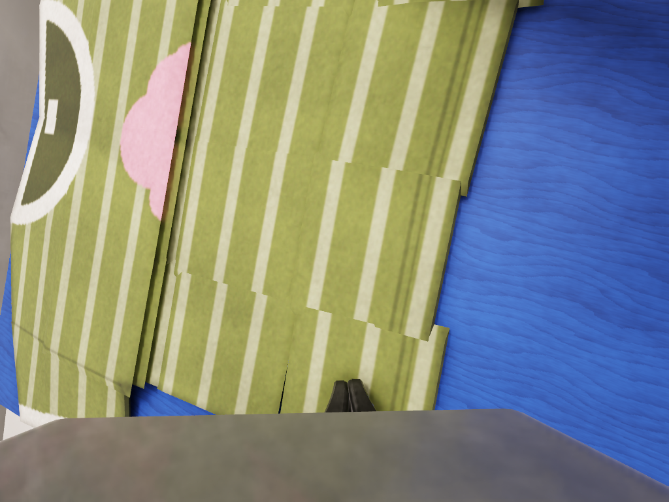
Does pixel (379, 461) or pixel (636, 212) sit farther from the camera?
Pixel (636, 212) is farther.
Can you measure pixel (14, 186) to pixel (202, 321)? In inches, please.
30.9 inches
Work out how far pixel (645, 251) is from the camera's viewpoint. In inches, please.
4.9 inches or so.
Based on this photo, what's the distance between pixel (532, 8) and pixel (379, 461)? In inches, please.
Straight line: 7.2 inches.
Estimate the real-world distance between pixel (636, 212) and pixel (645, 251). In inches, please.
They're about 0.6 inches apart.
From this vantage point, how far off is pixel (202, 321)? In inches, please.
About 7.2 inches from the camera.
